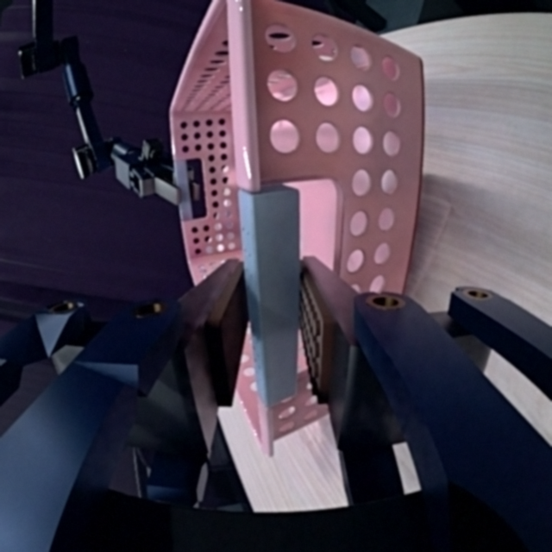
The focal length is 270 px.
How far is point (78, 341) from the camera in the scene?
36 millimetres

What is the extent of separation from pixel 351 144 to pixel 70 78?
0.704 metres

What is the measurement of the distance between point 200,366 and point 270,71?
71 millimetres

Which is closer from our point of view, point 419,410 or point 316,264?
point 419,410

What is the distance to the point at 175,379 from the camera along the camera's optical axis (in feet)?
0.116

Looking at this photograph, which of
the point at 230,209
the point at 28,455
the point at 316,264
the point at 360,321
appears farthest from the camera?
the point at 230,209

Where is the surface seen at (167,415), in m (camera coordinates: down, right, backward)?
(0.022, -0.017, -0.037)

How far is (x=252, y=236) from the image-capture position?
65 millimetres

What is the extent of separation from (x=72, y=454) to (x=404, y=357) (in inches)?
1.12

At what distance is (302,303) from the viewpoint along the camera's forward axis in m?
0.073

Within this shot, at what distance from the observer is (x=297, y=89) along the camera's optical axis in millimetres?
64

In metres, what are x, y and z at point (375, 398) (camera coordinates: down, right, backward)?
(0.019, 0.015, -0.037)

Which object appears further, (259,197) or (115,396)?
(259,197)

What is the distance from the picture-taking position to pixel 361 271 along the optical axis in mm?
106

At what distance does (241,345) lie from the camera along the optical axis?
7.1 centimetres

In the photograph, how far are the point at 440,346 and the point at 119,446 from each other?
3.2 cm

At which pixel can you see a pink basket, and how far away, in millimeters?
[326,132], 151 millimeters

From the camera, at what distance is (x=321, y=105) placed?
0.227ft
